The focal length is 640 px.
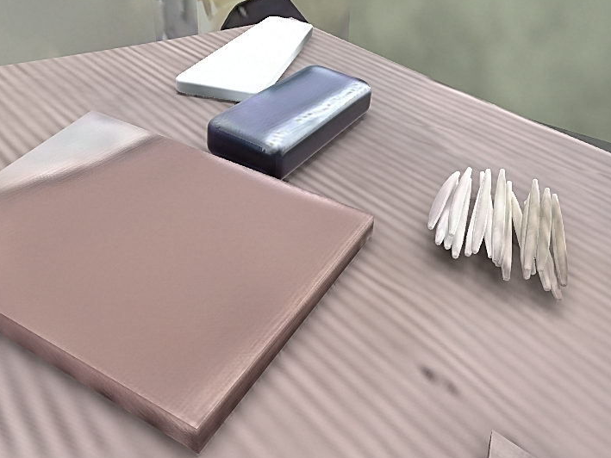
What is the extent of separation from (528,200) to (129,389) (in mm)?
227

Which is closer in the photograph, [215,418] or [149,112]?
[215,418]

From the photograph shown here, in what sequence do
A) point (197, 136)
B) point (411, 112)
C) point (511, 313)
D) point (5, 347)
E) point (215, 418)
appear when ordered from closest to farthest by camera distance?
point (215, 418), point (5, 347), point (511, 313), point (197, 136), point (411, 112)

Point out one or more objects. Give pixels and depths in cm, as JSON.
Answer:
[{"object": "dark rounded block", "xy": [262, 146], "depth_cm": 34.7}, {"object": "white slab", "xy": [221, 77], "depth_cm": 47.3}]

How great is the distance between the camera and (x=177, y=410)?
0.657ft

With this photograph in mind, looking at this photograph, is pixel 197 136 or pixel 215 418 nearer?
pixel 215 418

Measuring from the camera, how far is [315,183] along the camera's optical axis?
36.9 cm

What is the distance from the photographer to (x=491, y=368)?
25.3 cm

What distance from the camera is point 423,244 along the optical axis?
1.062ft

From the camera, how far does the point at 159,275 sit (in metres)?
0.26

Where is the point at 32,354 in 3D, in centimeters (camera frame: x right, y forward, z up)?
(-9.7, 23.0, -4.4)

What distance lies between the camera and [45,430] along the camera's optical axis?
8.01 inches

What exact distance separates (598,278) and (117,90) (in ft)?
1.12

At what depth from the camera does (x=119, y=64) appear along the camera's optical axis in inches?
19.95

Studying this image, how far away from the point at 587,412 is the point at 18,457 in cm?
19.4

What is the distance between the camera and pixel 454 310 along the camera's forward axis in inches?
11.06

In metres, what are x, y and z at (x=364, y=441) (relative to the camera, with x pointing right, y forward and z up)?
(0.019, 0.215, -0.070)

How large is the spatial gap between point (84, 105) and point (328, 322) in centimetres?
26.3
